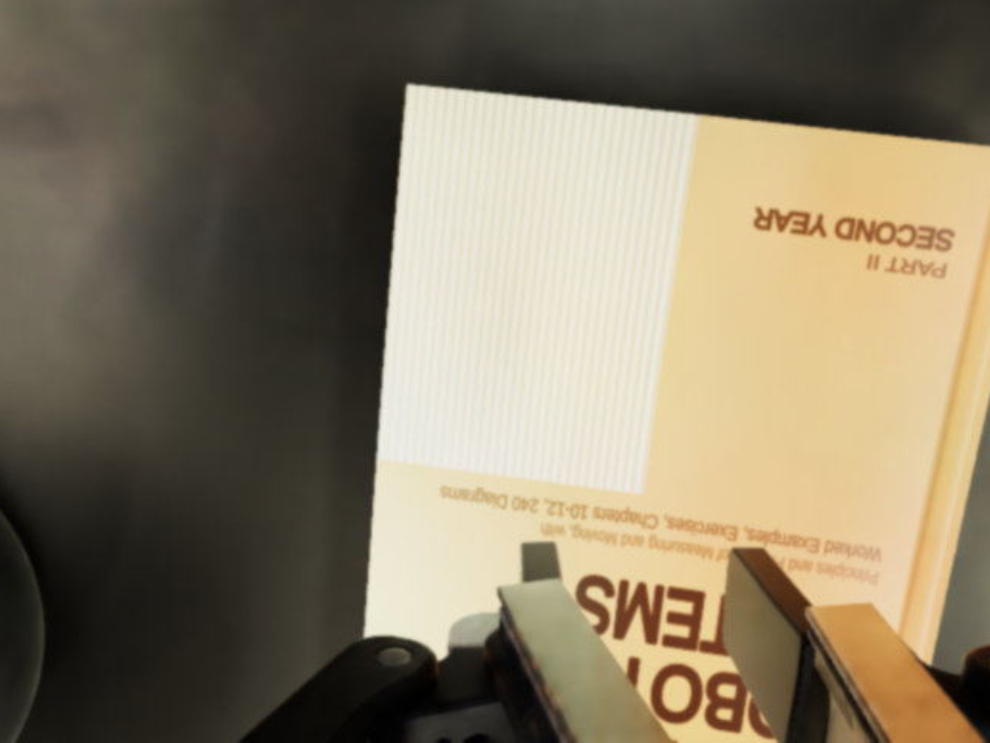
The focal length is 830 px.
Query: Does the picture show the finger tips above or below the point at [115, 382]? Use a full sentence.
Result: The finger tips appear below the point at [115, 382] in the picture.
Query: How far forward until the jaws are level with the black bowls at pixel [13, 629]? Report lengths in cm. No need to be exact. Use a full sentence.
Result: For the fingertips to be even with the black bowls at pixel [13, 629], the arm must advance 12 centimetres.
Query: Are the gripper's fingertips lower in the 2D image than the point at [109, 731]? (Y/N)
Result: N.
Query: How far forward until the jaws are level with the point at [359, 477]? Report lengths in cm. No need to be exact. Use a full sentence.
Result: For the fingertips to be even with the point at [359, 477], the arm must advance 15 centimetres.
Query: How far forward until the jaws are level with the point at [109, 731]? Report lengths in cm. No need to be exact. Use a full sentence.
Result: For the fingertips to be even with the point at [109, 731], the arm must advance 17 centimetres.
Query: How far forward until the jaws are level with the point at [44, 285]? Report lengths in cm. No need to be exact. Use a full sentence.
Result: For the fingertips to be even with the point at [44, 285], the arm must advance 16 centimetres.
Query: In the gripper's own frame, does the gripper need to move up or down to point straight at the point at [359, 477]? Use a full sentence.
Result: To aim directly at the point at [359, 477], the end effector must shift, in its own frame, down.
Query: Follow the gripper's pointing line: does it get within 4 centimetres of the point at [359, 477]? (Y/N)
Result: N.
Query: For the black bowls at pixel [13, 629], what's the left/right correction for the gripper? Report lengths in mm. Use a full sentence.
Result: Laterally, the black bowls at pixel [13, 629] lies away from the gripper tips by 197 millimetres to the left.
